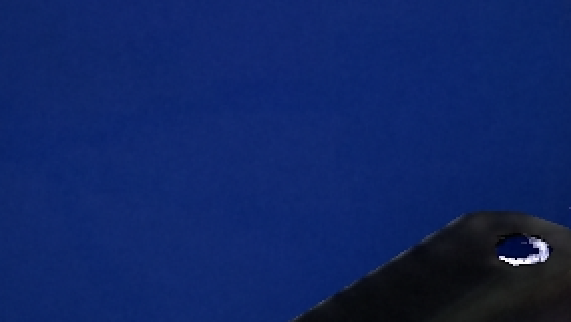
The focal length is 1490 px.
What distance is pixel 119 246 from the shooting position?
18.3 centimetres

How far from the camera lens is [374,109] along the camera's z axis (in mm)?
178

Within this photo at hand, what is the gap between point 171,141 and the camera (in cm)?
18.2

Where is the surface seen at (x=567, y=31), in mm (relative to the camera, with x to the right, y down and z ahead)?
(33, -15, 175)

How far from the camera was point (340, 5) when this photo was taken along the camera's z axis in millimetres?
179

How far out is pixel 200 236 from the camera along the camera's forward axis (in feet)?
0.597

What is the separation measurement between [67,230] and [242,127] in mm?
25

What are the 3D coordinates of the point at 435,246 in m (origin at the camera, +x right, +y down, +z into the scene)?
(0.012, 0.007, 0.121)

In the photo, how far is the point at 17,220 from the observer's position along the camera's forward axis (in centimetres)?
18.5

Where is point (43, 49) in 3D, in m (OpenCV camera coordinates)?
(-0.029, -0.013, 0.184)

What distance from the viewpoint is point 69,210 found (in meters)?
0.184

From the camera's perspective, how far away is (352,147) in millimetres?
179

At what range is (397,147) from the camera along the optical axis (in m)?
0.178
